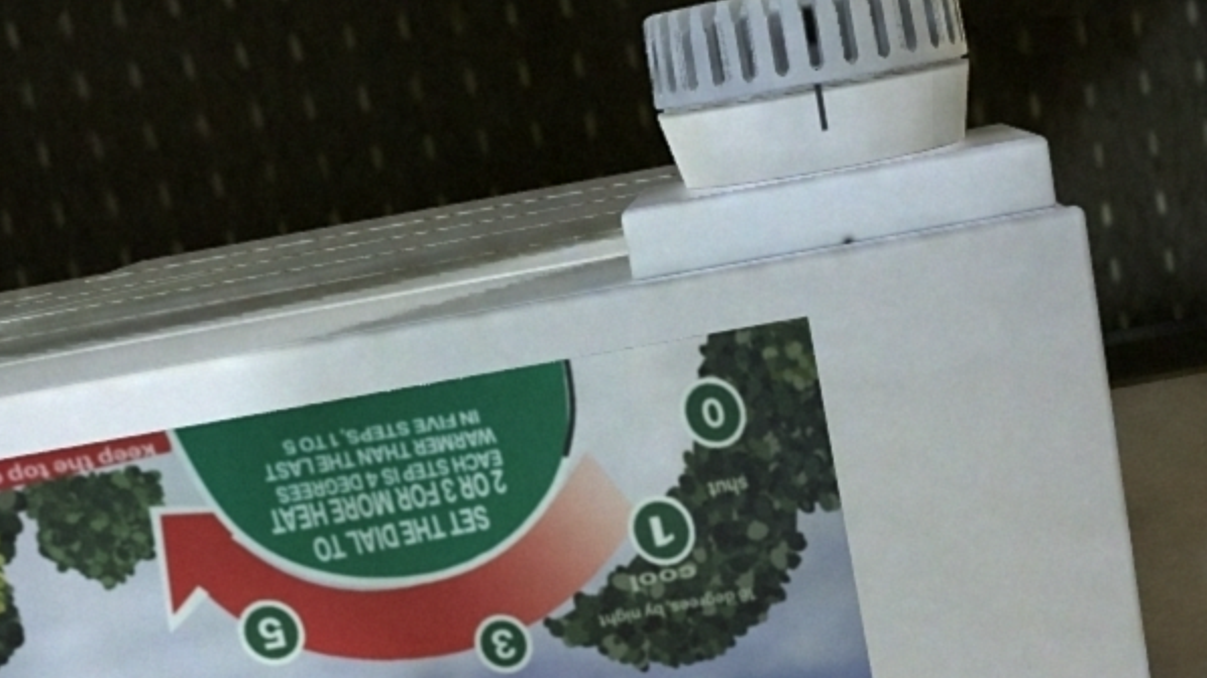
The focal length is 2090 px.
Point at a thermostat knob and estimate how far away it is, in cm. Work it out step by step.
Pixel: (705, 53)
Opposite edges: (648, 63), (958, 7)
Apparent size = √((958 − 648)² + (63 − 7)²) = 315 px
Physical size ≈ 5.8 cm
Distance = focal length × physical size ÷ apparent size = 2090 × 5.8 ÷ 315 = 38.5 cm
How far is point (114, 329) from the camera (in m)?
0.483
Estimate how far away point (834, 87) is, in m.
0.371
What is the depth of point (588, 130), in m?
0.943
